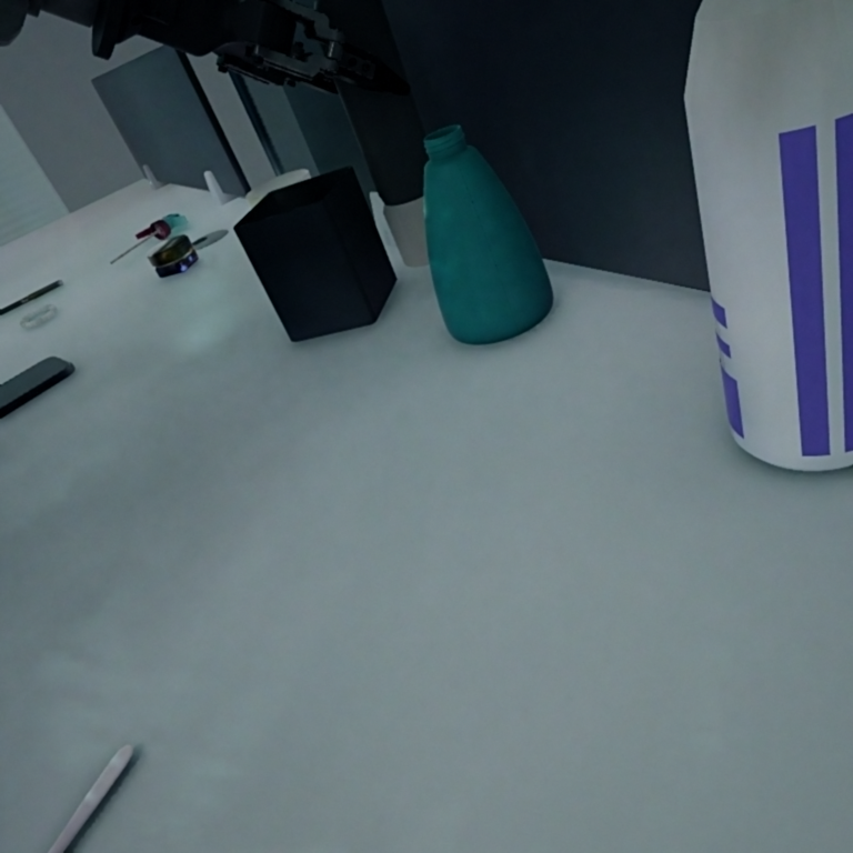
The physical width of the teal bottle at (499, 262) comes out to 2.7 inches.
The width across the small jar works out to 2.3 inches.
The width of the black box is 4.5 inches.
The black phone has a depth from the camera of 30.7 inches.
